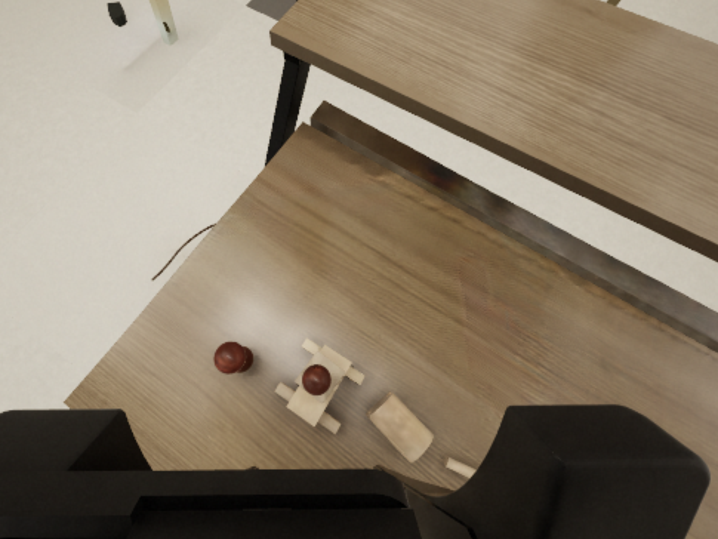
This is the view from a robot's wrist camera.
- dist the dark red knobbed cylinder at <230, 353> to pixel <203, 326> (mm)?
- roughly 80 millimeters
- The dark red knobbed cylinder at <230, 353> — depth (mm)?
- roughly 258 millimeters
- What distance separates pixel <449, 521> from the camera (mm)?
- roughly 71 millimeters
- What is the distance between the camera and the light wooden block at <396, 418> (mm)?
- roughly 289 millimeters
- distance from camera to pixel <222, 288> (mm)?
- roughly 331 millimeters
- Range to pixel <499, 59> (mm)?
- roughly 291 millimeters
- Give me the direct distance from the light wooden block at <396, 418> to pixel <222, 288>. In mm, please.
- roughly 214 millimeters
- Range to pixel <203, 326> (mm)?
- roughly 317 millimeters
